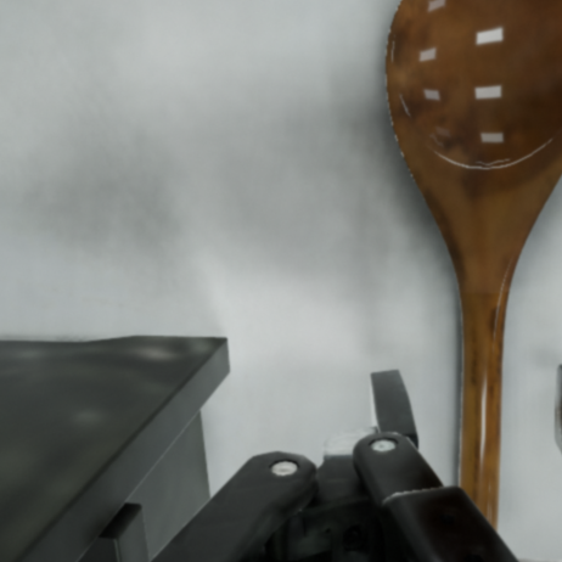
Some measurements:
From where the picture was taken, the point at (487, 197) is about 16.5 cm away.
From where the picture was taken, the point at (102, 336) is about 21.6 cm away.
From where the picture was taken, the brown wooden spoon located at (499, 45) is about 16.0 cm away.
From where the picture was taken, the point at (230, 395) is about 21.0 cm away.
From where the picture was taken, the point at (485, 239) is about 16.8 cm away.
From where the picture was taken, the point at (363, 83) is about 17.5 cm away.
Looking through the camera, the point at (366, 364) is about 19.6 cm away.
